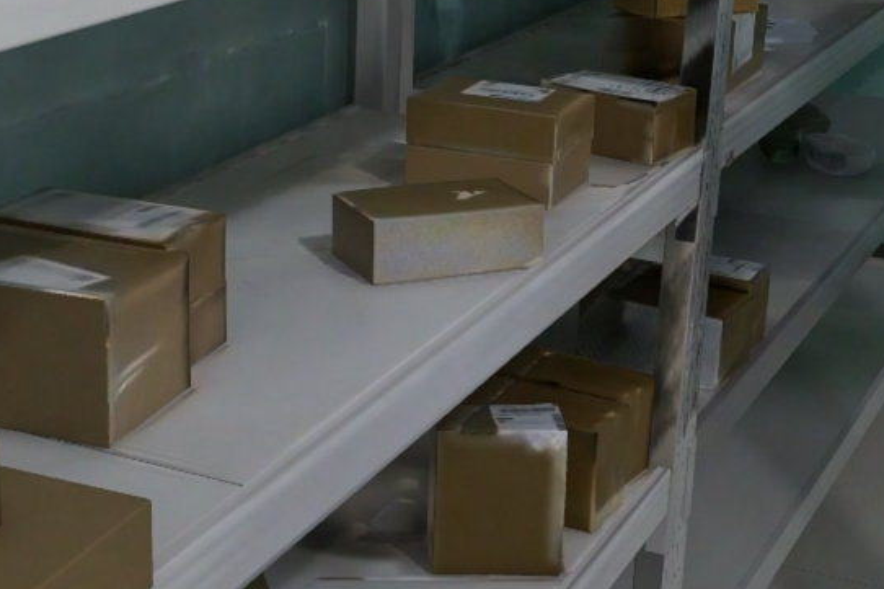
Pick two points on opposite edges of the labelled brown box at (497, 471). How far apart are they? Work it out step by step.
Physical size ≈ 16.4 cm
Endpoints: (494, 575), (499, 404)
Apparent size = √((499 − 494)² + (575 − 404)²) = 171 px
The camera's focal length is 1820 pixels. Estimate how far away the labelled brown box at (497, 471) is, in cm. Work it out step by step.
Depth = focal length × physical size / apparent size = 1820 × 16.4 / 171 = 174.5 cm
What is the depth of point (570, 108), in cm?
164.5
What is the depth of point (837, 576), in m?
2.881
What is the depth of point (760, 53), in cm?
218.1
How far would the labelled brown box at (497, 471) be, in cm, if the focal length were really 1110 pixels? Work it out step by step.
Depth = focal length × physical size / apparent size = 1110 × 16.4 / 171 = 106.5 cm
